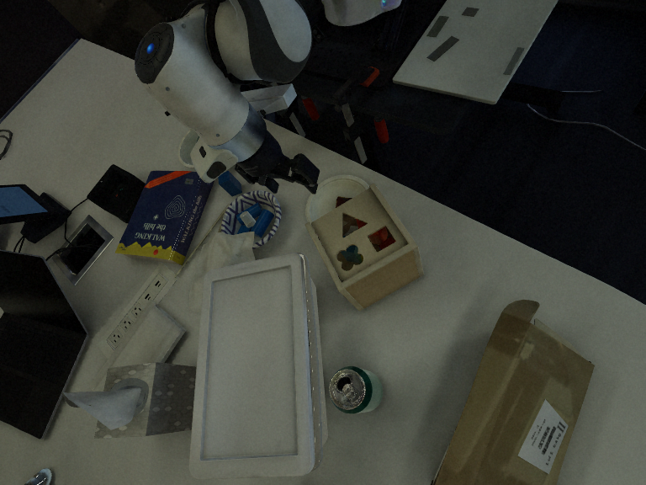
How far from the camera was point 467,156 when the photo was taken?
61.23 inches

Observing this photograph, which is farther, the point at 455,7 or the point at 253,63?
the point at 455,7

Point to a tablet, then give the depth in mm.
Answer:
(12, 207), 970 mm

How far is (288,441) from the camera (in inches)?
19.65

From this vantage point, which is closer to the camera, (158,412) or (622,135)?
(158,412)

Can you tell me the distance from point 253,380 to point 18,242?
38.38 inches

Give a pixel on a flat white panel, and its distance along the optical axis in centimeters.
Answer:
(451, 52), 63.7 centimeters

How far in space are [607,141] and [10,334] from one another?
2.106 meters

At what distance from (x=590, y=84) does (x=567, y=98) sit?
0.107m

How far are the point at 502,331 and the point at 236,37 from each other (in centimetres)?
50.8

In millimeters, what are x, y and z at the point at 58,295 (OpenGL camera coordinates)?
(-601, -121, -794)

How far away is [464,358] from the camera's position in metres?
0.577

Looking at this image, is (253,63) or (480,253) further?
(480,253)

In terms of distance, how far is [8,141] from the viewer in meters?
1.359

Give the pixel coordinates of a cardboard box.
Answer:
(510, 418)

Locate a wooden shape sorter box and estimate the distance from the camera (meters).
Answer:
(376, 276), 0.558 meters

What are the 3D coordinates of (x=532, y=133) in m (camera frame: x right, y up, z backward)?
(0.897, 0.467, -1.500)

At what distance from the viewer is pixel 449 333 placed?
0.599 m

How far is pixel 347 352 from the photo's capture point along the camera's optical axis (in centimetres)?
64.1

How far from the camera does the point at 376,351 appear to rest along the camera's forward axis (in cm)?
62.6

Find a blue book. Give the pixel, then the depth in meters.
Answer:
(174, 195), 0.891 meters

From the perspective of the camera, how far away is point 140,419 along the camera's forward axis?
0.576 meters
